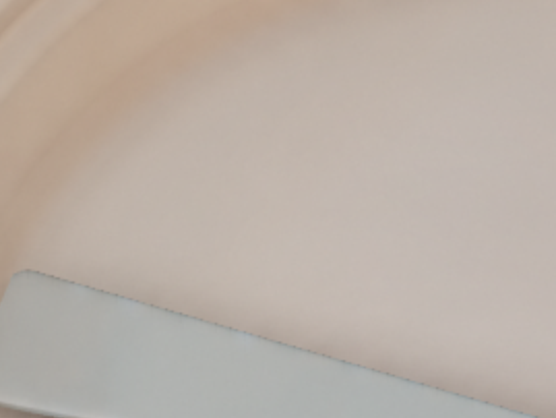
Tell me the distance from the viewpoint to the silver spoon at x=269, y=392.
1) 0.631 meters
2) 1.038 meters
-> 1
Can you tell how far pixel x=11, y=359 is from the camera?
1) 0.634 meters
2) 0.942 meters
-> 1
What's the range from the camera to pixel x=222, y=249?
1) 0.990 meters
2) 0.651 meters
-> 2
Determine the distance from the silver spoon at x=269, y=392 to pixel x=288, y=25.
1) 0.062 meters
2) 0.095 meters
-> 1
